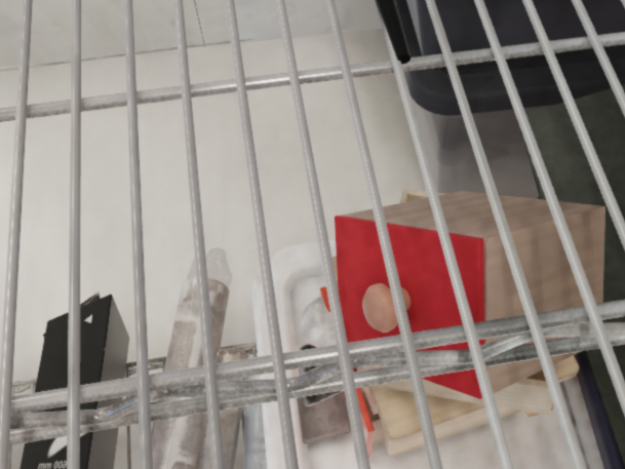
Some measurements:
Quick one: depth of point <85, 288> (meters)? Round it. Approximately 1.08 m.
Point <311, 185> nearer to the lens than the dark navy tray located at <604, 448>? Yep.
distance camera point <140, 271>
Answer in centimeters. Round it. Approximately 25 cm.
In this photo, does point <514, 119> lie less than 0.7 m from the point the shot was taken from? Nope.
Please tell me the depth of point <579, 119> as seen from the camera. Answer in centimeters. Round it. Approximately 28 cm.
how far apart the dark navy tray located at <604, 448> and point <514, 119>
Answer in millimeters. Approximately 408 mm.
